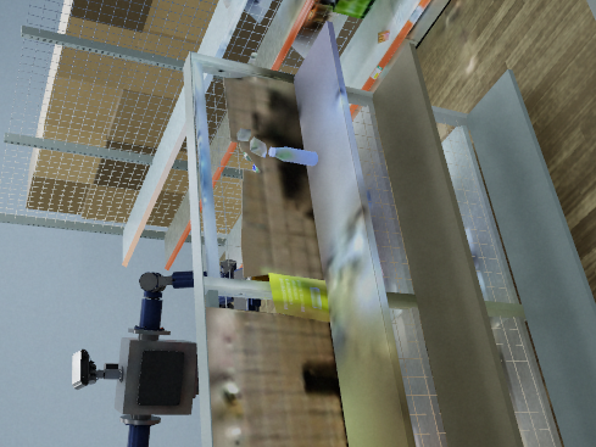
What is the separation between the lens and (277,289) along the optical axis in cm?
224.7

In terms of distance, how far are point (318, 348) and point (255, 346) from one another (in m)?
0.210

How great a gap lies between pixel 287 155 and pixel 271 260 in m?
0.366

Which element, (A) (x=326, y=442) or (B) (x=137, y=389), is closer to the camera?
(A) (x=326, y=442)

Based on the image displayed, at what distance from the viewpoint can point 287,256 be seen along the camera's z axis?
2380mm

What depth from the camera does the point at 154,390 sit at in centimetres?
290.5

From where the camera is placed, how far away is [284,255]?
2.379m

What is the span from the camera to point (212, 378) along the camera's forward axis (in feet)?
6.687

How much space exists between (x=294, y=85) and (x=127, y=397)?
4.383 ft

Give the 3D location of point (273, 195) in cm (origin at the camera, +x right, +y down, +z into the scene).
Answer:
(-8.1, -9.3, 249.4)

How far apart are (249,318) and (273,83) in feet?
3.243

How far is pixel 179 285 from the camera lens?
115.28 inches

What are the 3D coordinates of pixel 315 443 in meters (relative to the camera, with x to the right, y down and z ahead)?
(0.047, 0.613, 2.068)

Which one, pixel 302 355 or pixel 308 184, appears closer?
pixel 302 355

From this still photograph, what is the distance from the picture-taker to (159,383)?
2.914m

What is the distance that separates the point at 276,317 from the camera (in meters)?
2.235
